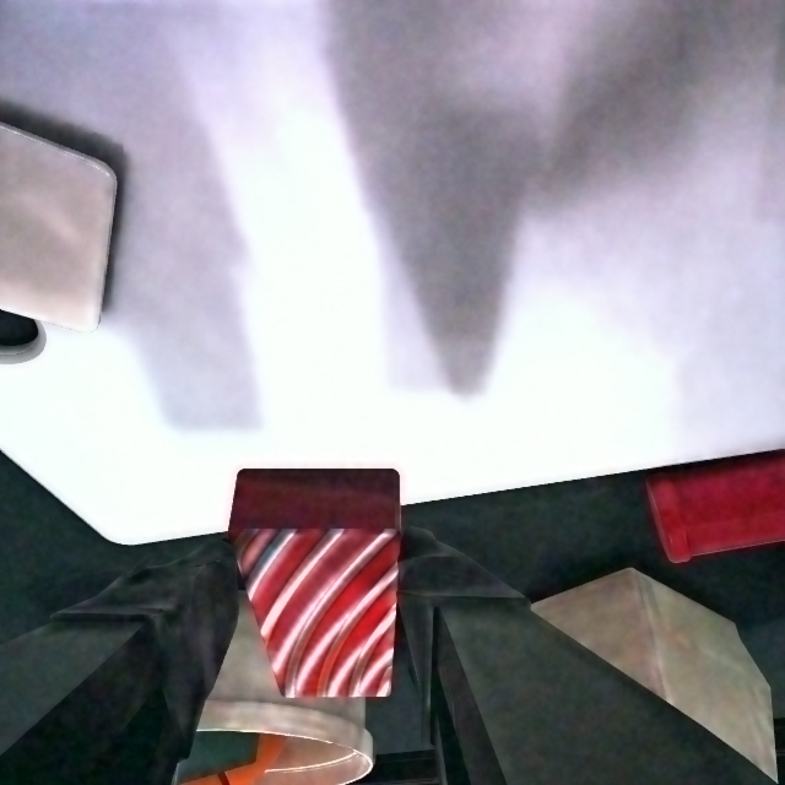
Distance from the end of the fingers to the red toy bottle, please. ~143 mm
